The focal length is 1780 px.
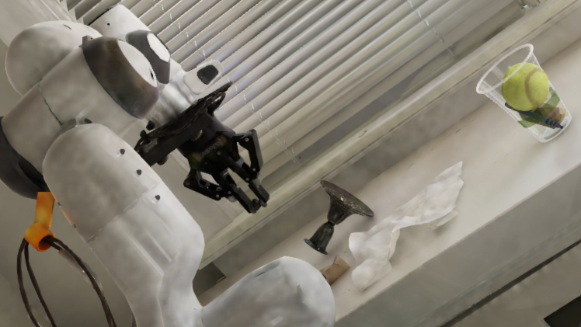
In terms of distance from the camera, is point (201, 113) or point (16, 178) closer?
point (16, 178)

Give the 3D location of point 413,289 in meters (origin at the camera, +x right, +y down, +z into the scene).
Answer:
(0.161, 0.165, 2.330)

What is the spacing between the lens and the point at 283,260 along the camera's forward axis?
195.3cm

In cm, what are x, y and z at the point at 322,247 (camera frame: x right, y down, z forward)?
(4.7, 12.4, 262.4)

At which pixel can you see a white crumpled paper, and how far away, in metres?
[448,184], 2.461 metres

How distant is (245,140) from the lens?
8.318 feet

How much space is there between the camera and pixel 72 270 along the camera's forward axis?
3.005 m

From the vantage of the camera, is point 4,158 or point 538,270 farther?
point 538,270

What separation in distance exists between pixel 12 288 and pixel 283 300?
3.992 ft

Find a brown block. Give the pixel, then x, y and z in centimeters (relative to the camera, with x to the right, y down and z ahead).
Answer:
(334, 269), at (6.2, 14.9, 250.7)

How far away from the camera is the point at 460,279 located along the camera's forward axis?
2307mm

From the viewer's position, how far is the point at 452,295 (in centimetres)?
232.2

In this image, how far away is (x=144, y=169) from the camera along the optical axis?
195.8 centimetres

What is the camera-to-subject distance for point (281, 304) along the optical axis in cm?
192.0

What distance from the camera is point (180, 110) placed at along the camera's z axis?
2.507 meters

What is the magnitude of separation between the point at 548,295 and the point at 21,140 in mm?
733

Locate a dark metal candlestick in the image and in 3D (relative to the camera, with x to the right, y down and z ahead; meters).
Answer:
[339, 214], at (0.072, 0.075, 2.611)

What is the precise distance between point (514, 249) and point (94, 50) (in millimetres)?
616

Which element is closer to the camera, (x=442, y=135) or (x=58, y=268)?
(x=442, y=135)

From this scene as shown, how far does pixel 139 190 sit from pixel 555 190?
0.569 metres
